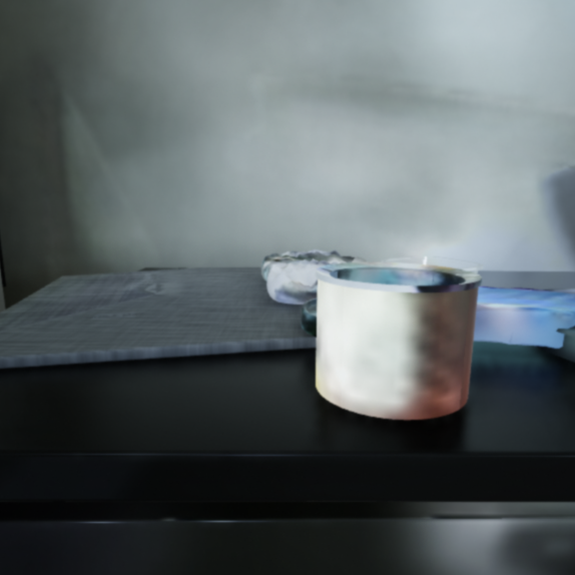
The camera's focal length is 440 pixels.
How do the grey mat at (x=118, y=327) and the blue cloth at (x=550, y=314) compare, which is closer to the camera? the blue cloth
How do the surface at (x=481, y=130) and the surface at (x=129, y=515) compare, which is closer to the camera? the surface at (x=129, y=515)
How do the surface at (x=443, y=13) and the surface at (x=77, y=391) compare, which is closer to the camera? the surface at (x=77, y=391)
